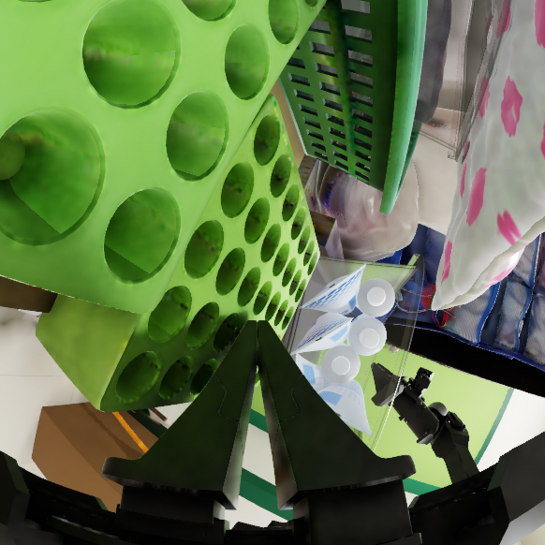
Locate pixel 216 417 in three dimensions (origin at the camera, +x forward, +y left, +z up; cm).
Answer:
(6.9, 1.3, -3.7)

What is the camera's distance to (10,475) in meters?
0.039

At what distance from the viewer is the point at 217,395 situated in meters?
0.076

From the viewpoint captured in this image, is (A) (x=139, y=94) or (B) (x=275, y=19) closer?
(A) (x=139, y=94)

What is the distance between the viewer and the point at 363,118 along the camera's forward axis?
12.6cm

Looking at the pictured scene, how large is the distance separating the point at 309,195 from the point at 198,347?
173 millimetres

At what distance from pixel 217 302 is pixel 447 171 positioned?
1.004 ft

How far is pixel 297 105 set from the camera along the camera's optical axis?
145 millimetres

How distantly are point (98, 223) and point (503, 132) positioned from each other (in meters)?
0.130

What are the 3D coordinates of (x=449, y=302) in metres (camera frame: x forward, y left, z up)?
(0.142, -0.095, -0.018)

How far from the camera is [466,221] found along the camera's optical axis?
0.405ft

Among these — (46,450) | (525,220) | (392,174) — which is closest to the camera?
(525,220)

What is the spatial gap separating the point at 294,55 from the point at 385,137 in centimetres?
5.8

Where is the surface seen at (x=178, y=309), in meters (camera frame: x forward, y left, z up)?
(0.080, 0.026, -0.011)

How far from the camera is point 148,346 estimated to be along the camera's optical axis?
0.067 m

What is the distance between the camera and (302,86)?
4.97 inches

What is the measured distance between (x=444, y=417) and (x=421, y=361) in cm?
120.1

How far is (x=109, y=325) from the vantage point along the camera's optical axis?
62 mm

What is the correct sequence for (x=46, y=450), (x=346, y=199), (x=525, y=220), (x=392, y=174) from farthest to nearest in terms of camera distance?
(x=46, y=450) > (x=346, y=199) > (x=392, y=174) > (x=525, y=220)

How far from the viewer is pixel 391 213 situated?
0.943ft

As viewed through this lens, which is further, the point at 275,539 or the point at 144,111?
the point at 275,539

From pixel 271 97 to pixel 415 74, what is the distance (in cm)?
4.8

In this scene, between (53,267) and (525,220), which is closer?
(53,267)
